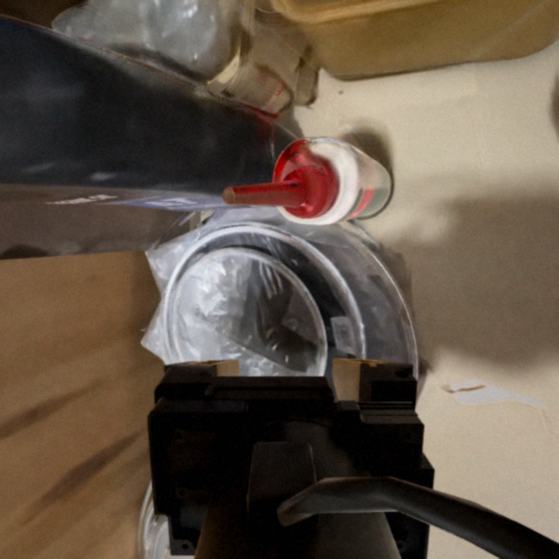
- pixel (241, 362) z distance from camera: 280 mm
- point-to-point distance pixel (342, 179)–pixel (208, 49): 107 mm
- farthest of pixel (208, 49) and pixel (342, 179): pixel (208, 49)
